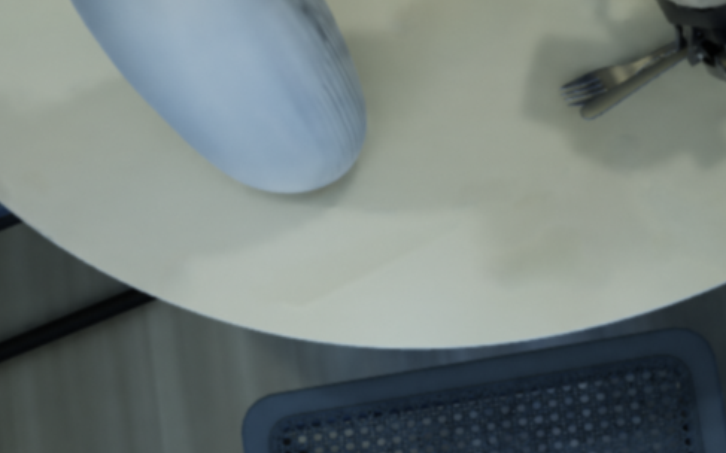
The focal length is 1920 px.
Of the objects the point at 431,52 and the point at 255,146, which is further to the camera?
the point at 431,52

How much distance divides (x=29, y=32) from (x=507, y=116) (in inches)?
16.27

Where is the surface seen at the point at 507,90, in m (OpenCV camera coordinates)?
(0.116, -0.109, 1.538)

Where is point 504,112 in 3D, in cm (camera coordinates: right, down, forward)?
(11.3, -9.1, 153.4)

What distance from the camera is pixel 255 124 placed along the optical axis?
52.40 inches

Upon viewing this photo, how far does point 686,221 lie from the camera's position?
148.7 centimetres

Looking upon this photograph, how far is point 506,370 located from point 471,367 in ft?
0.11

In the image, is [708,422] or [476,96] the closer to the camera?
[476,96]

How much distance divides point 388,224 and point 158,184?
0.634ft

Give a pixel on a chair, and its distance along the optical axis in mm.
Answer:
[266, 431], 1815 mm

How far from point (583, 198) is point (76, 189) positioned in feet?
1.35

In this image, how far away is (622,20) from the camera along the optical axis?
153.9cm

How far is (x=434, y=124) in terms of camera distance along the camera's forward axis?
1.54 meters

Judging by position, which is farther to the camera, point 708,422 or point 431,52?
point 708,422

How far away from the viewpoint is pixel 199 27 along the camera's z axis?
3.883 ft

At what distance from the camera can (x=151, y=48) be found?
1226 millimetres

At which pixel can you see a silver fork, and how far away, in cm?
[617, 75], 152.4 cm

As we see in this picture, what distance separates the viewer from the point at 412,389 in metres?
1.80

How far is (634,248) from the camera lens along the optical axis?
1488 mm
